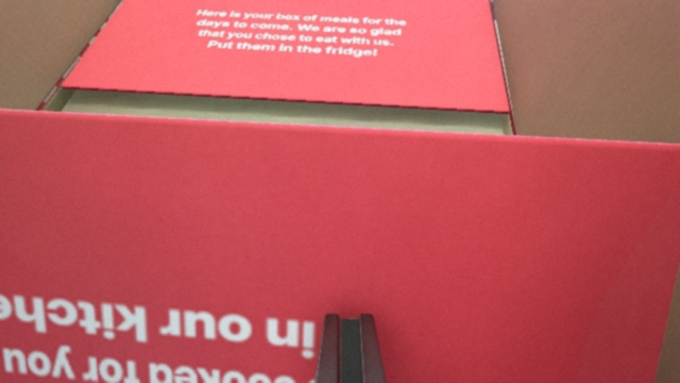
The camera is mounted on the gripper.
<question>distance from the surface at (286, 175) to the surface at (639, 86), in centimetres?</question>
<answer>About 17.0 centimetres apart.</answer>
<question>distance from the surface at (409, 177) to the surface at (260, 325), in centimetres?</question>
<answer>About 6.0 centimetres apart.</answer>
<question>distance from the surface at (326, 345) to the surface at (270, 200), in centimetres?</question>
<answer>About 4.0 centimetres apart.</answer>
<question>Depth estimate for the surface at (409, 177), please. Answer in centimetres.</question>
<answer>Estimated at 12.8 centimetres.</answer>
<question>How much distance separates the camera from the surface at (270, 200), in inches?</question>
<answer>5.2 inches or so.</answer>
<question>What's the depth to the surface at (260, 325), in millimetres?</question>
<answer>Around 142 millimetres.</answer>
